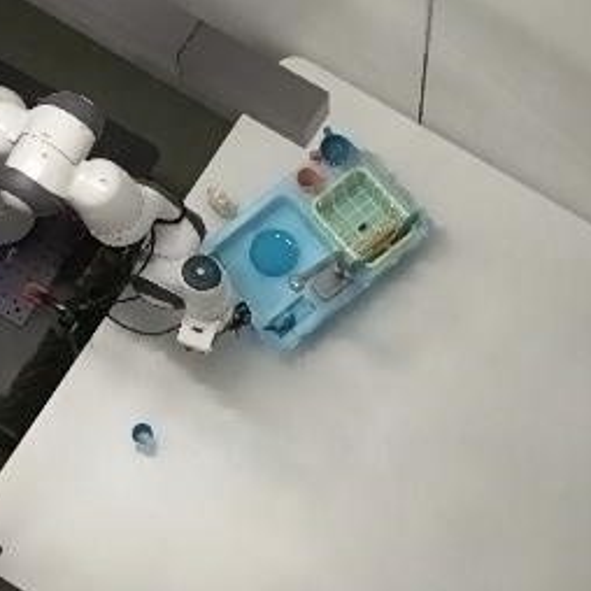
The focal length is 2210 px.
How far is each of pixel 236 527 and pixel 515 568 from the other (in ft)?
1.747

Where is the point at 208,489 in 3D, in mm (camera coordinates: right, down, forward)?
(-167, 373, 4234)

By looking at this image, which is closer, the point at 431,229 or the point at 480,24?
the point at 480,24

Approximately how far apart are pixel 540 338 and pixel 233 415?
615 mm

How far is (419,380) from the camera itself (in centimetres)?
429.4

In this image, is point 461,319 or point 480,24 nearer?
point 480,24

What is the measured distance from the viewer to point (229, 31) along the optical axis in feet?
15.153

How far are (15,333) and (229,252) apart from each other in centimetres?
45.2

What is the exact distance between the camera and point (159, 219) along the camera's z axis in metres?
3.909

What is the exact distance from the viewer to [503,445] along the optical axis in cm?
425.6

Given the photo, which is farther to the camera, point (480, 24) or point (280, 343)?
point (280, 343)

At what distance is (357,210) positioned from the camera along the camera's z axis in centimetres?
434.6

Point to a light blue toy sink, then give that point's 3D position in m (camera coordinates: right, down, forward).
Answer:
[271,292], at (-0.048, -0.007, 4.307)

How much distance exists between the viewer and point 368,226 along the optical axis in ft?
14.250

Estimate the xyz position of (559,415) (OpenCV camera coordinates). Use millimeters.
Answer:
(506, 230, 4272)

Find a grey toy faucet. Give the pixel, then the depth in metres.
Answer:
(329, 285), 4.232 metres

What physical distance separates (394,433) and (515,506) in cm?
26.7

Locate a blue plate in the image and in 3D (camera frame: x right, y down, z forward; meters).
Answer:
[282, 254], at (-0.025, -0.080, 4.324)

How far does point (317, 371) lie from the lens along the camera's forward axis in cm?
430.1

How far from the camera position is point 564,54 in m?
3.758
